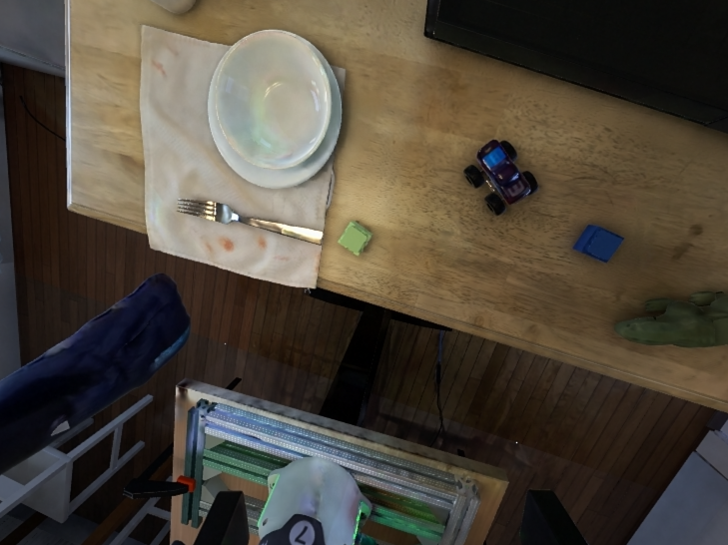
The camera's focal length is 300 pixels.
From the camera, how far is the fork at pixel (224, 210)?
Answer:
41.1 cm
Estimate depth: the green dinosaur toy at pixel (716, 325).
Answer:
30.3 cm
What's the distance from my viewpoint to the purple monster truck toy at pixel (514, 185)?
Answer:
31.1 cm
Find the distance between the blue toy brick at pixel (597, 245) and the camera.
Answer:
32.8 cm
In this image, is the white bowl at pixel (272, 117) over 80 cm away from the camera?
Answer:
Nope
i need the depth for the light green toy block at pixel (349, 241)
Answer:
37.3 cm
Looking at this photo, would you say the point at (451, 285) is nearer to the camera than the point at (464, 381)?
Answer:
Yep
What's the camera depth reading for the point at (226, 0)?
Answer:
35.1 cm
